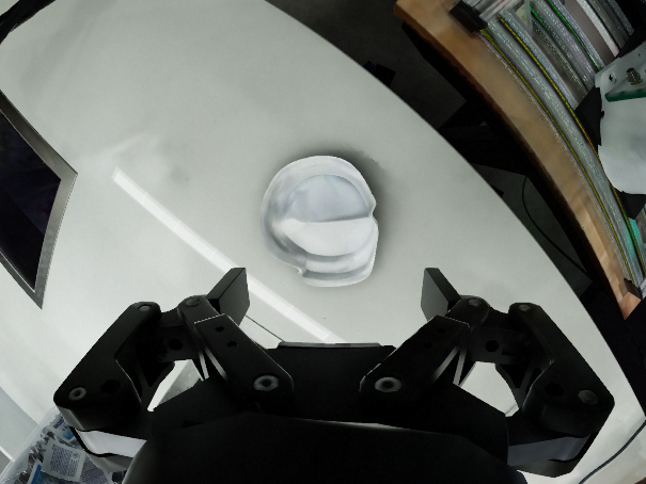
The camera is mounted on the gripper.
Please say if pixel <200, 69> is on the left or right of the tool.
left
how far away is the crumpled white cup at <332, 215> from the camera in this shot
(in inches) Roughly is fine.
8 inches
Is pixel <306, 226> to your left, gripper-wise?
yep
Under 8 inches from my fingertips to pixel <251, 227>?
yep
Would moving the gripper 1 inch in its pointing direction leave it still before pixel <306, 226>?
yep
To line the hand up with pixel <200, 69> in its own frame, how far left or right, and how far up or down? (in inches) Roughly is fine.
left 4 inches; up 5 inches
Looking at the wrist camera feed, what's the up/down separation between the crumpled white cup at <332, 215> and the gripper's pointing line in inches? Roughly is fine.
up 1 inch
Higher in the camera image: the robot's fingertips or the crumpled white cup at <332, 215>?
the crumpled white cup at <332, 215>
